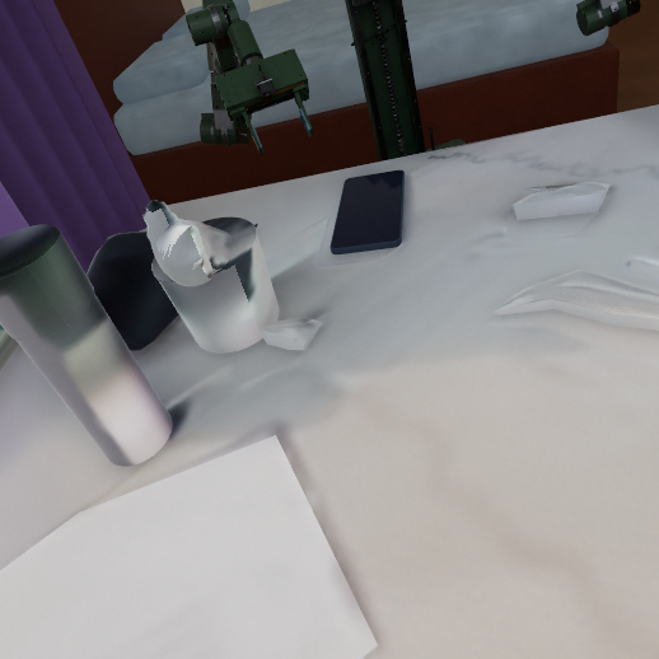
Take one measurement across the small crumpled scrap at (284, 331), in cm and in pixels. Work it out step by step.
Real size ≈ 5.3 cm
Edge pixels: (258, 330), (313, 334)
Size in the image = sqrt((313 - 258)^2 + (334 - 330)^2) = 55 px
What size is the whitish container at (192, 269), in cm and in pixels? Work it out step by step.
Real size ≈ 13.3 cm
Edge pixels: (196, 221), (233, 352)
Size in the image = sqrt((233 - 196)^2 + (352 - 221)^2) = 136 px
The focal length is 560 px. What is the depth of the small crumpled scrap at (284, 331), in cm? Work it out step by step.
Distance = focal length * real size / size in the image = 560 * 5.3 / 55 = 54.0 cm
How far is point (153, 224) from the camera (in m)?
0.442
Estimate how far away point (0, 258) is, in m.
0.373
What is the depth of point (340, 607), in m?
0.338
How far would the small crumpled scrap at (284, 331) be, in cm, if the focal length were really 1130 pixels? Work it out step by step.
Distance = focal length * real size / size in the image = 1130 * 5.3 / 55 = 108.9 cm
